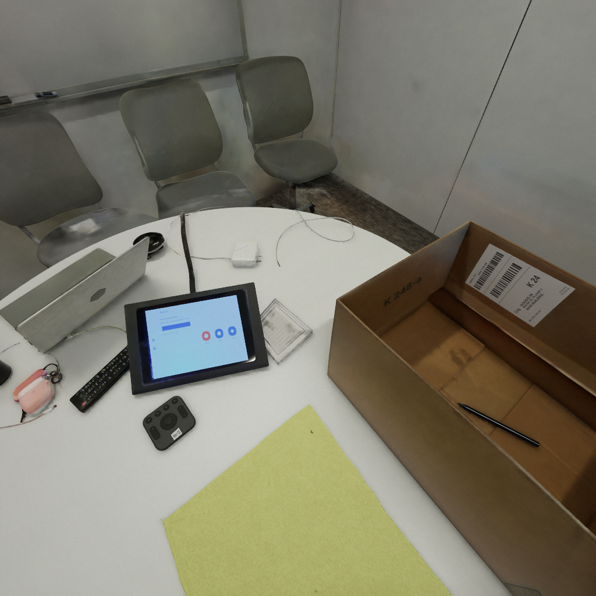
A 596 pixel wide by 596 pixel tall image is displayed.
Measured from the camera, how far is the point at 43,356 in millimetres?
689

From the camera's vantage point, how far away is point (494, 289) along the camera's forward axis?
596mm

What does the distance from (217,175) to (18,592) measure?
5.423ft

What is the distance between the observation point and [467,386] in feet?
2.040

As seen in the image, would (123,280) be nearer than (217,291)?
No

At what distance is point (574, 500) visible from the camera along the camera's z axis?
48.6 centimetres

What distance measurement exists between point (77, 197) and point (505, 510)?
1.863 m

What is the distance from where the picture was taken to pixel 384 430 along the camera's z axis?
0.526 m

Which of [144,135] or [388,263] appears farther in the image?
[144,135]

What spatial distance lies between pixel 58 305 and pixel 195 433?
378 mm

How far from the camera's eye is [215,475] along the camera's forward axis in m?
0.524

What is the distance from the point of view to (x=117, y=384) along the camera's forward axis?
0.641 metres

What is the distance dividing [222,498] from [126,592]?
170 mm

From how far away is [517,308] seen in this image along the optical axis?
1.878 feet

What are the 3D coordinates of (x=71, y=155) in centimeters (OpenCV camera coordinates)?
(-105.4, -66.5, 132.6)

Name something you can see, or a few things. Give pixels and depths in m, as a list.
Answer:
- chair [169, 128]: 1.473 m
- silver laptop [76, 306]: 0.639 m
- writing utensil [489, 418]: 0.565 m
- dark tablet [155, 341]: 0.636 m
- dark square remote [174, 426]: 0.571 m
- clear flat square [290, 336]: 0.700 m

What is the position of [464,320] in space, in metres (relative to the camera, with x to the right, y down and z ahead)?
(0.409, 0.055, 0.701)

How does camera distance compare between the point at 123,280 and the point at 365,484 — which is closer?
the point at 365,484
